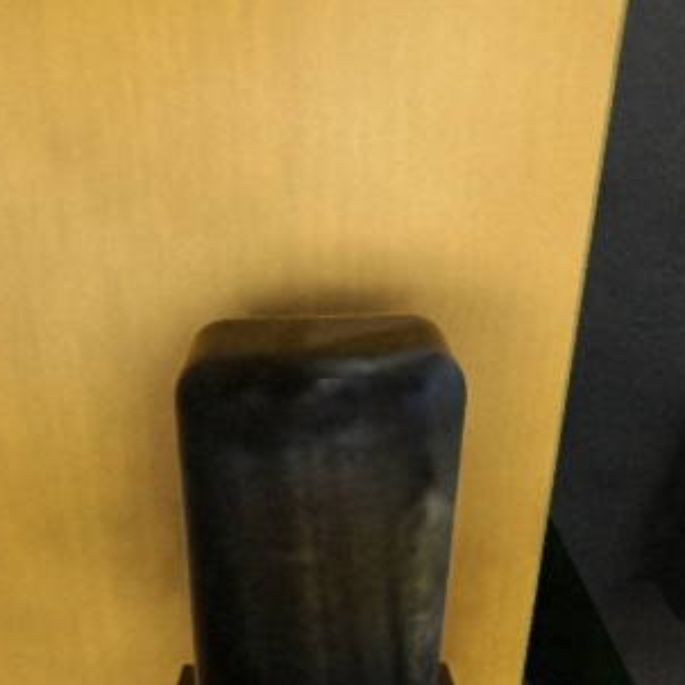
depth of the long black box at [354, 522] (mm):
110
which farther the surface at [139, 443] vs the surface at [66, 663]:
surface at [66, 663]
the surface at [311, 656] distance from viewpoint (mm):
121
the long black box at [354, 522] distance from the surface at [579, 125] (mm):
75
sensor-to-surface at [579, 125] distance (mm):
121
nearest pick (the surface at [60, 393], the surface at [7, 620]):
surface at [60, 393]
